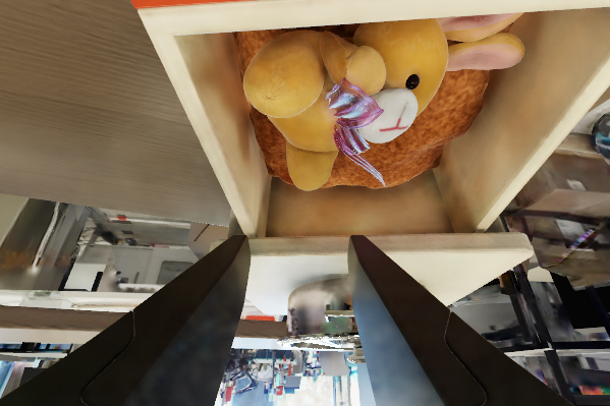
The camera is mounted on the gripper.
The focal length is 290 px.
Question: from the fingertips, is pixel (x=383, y=9) under 8 centimetres away
Answer: Yes.

Question: Distance of pixel (x=77, y=97) from the gripper fingertips in centimeters? Digits only.
Answer: 20.3

